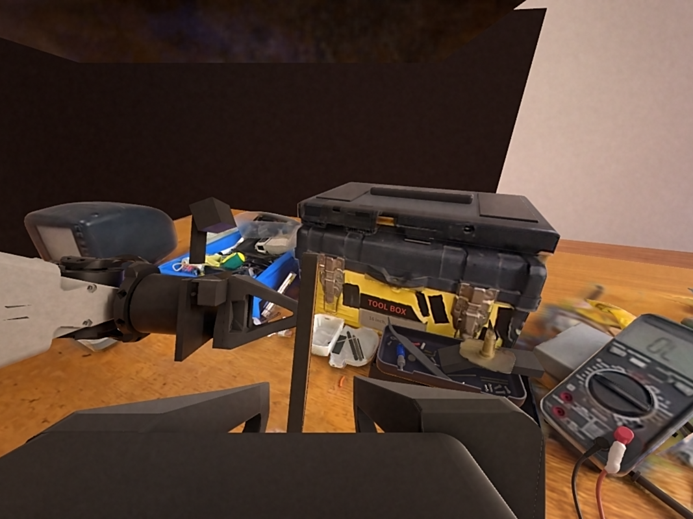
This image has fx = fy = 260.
Q: Looking from the camera, how much further away is the white plastic case @ x=327, y=329 than the red test lead plug @ x=624, y=436?
A: 0.200 m.
Q: Find the depth of the multimeter @ x=666, y=364.
A: Its depth is about 0.300 m.
Q: When you look at this picture and think about how far things are from the camera, which would you say is nearer, the spot at x=371, y=466 or the spot at x=65, y=278?
A: I'd say the spot at x=371, y=466.
Q: Need depth of the spot at x=441, y=241 from the camera.
A: 0.368 m from the camera.
Q: Looking at this photo, is the spot at x=360, y=216 or the spot at x=67, y=283 farther from where the picture was taken?
A: The spot at x=360, y=216 sits farther back.
Q: need distance the white plastic case @ x=327, y=329 to the multimeter @ x=666, y=364
A: 0.404 m
Q: Is the spot at x=245, y=331 or is the spot at x=651, y=415 the farther one from the camera?
A: Looks like the spot at x=651, y=415.
Q: What distance is there between the red test lead plug @ x=624, y=436 and the spot at x=441, y=241?
A: About 0.253 m apart.
